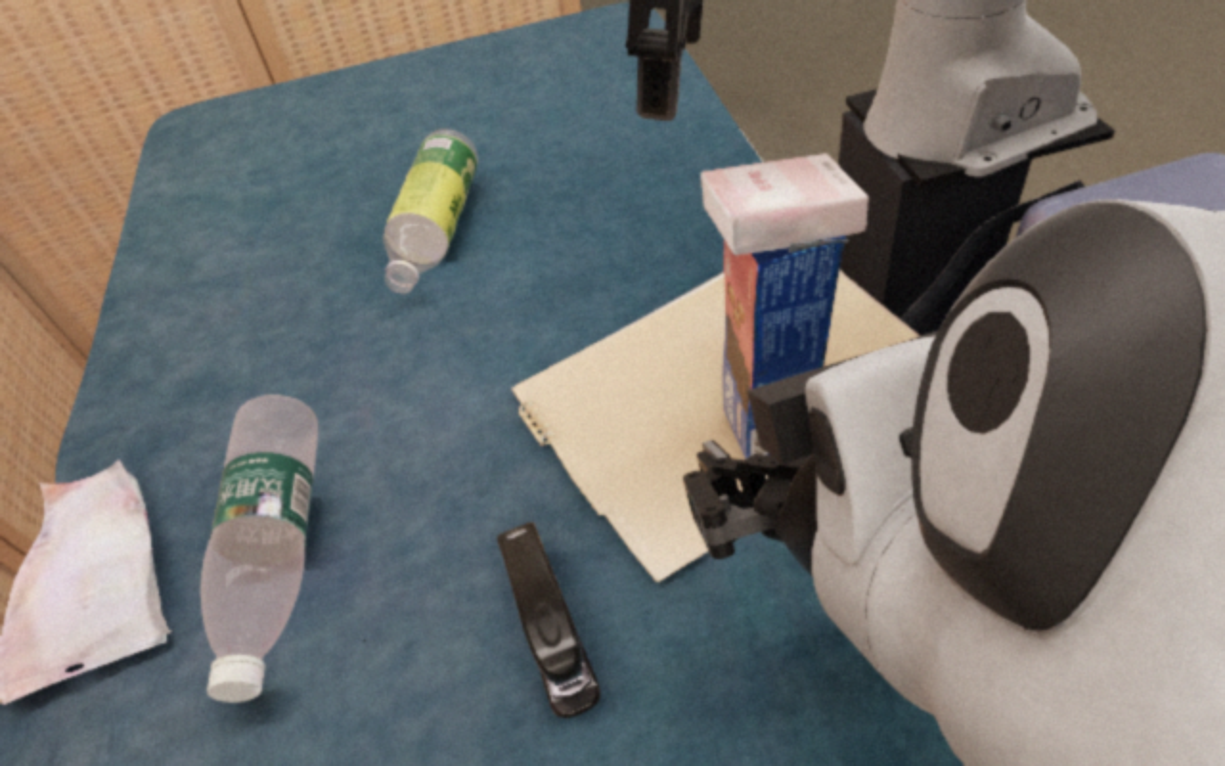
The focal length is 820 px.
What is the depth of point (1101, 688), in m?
0.188
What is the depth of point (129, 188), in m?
1.266
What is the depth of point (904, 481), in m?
0.289
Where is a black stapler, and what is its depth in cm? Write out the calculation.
Pixel: (559, 630)
Opposite edges: (514, 528), (581, 714)
Apparent size = sqrt((581 - 514)^2 + (714 - 528)^2) = 198 px
Real size ≈ 12.2 cm
Distance from the camera = focal length * real size / apparent size = 820 * 12.2 / 198 = 50.5 cm
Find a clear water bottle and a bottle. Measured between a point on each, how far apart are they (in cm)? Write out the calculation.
Clear water bottle: at (238, 590), depth ≈ 51.7 cm
Bottle: at (452, 163), depth ≈ 82.3 cm
Difference in the image plane ≈ 36.0 cm
Depth difference = 82.3 - 51.7 = 30.6 cm
Distance = sqrt(difference in the image plane^2 + depth difference^2) = sqrt(36.0^2 + 30.6^2) = 47.2 cm
